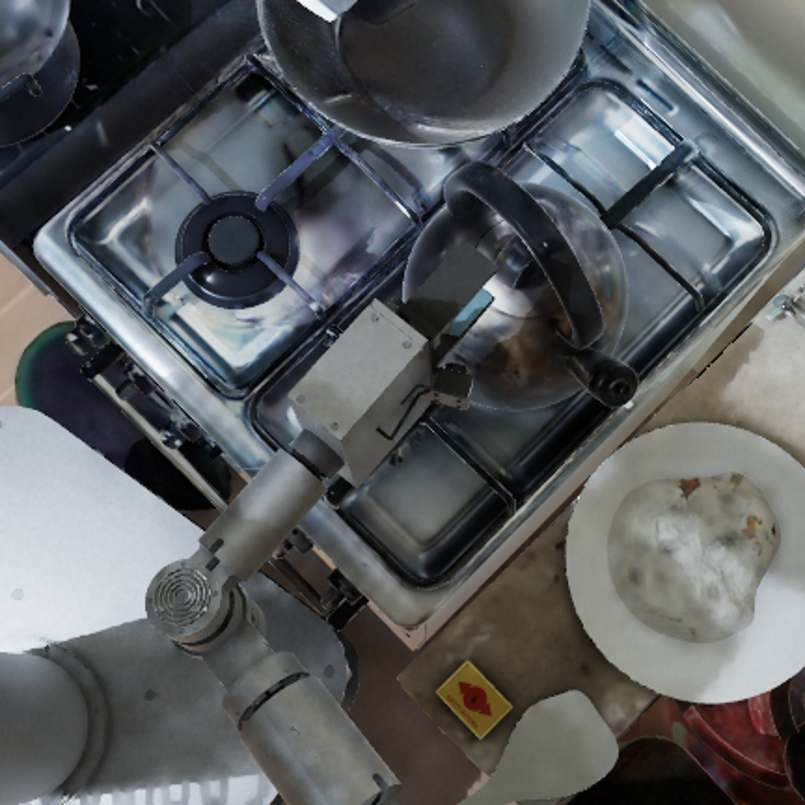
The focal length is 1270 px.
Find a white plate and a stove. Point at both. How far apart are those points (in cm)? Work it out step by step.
White plate: pixel (785, 647), depth ≈ 100.8 cm
Stove: pixel (159, 287), depth ≈ 110.4 cm
Difference in the image plane ≈ 59.8 cm
Depth difference = 110.4 − 100.8 = 9.6 cm
Distance = √(difference in the image plane² + depth difference²) = √(59.8² + 9.6²) = 60.6 cm
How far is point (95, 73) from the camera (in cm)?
112.5
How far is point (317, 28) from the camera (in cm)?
115.1
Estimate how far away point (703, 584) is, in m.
1.01
